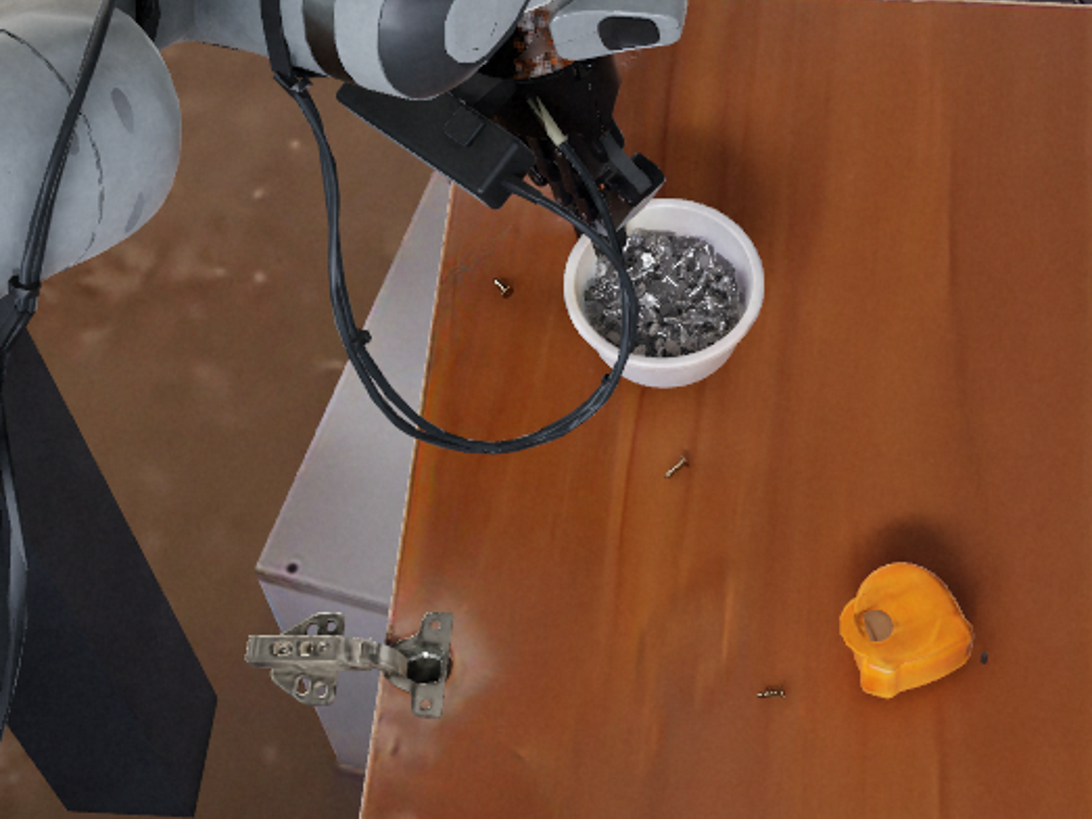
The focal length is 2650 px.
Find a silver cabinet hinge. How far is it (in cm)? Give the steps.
Pixel: (326, 657)
Edges: (250, 665), (446, 665)
Apparent span = 446 − 250 = 196 px
Real span ≈ 10.8 cm
Distance = focal length × real span ÷ apparent span = 2650 × 10.8 ÷ 196 = 146.0 cm
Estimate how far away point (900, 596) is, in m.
1.464
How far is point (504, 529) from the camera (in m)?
1.524
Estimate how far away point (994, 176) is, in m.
1.653
